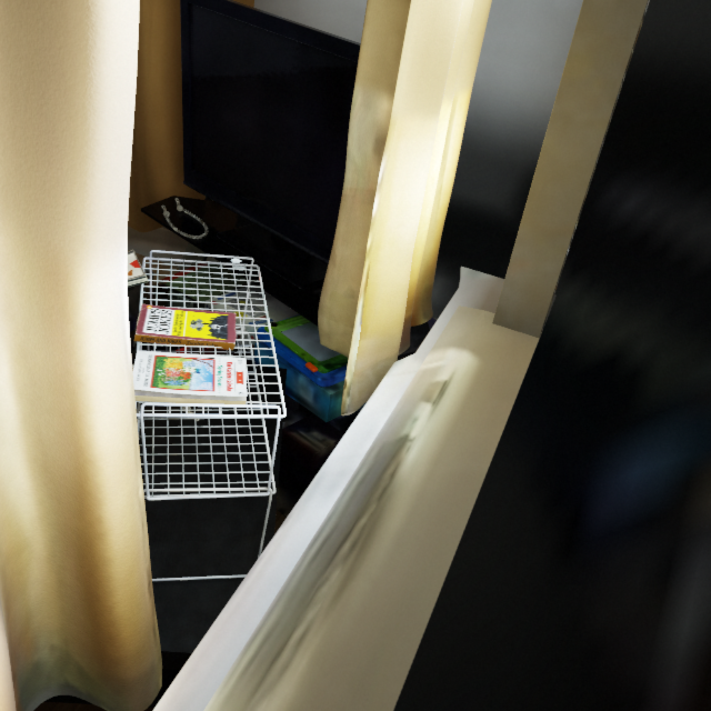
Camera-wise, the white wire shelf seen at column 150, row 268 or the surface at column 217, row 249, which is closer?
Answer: The white wire shelf seen at column 150, row 268
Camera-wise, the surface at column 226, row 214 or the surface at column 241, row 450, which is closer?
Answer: The surface at column 241, row 450
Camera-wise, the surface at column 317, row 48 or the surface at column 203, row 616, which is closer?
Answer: The surface at column 203, row 616
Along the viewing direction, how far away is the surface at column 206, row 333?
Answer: About 1.47 m
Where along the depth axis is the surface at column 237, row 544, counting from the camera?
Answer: About 1.56 m
